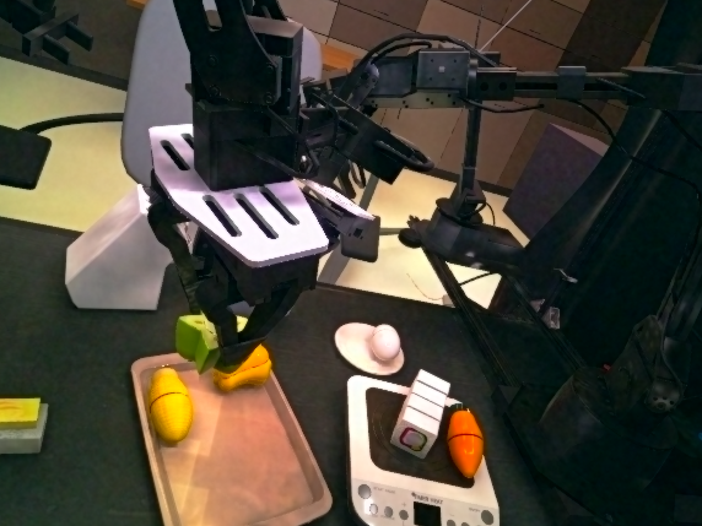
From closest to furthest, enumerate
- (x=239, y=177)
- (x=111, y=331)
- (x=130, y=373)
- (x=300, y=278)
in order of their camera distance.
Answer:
(x=300, y=278) < (x=239, y=177) < (x=130, y=373) < (x=111, y=331)

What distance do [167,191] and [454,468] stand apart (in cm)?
41.7

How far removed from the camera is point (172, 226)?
0.319 meters

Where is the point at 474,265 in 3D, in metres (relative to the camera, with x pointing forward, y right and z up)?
(1.018, 0.240, -0.005)

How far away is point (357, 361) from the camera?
26.71 inches

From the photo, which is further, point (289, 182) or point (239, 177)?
point (289, 182)

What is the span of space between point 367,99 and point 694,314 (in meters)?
0.388

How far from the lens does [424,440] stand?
20.44 inches

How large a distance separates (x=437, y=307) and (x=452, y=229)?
203 mm

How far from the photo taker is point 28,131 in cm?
120.1

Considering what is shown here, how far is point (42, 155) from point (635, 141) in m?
1.184

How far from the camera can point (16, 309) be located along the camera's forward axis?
562 mm

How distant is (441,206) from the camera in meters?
1.008

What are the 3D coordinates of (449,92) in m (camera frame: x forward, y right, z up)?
(0.468, 0.088, 0.153)

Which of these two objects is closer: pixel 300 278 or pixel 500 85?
pixel 300 278

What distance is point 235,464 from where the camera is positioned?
0.489 meters

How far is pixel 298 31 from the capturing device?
232 mm
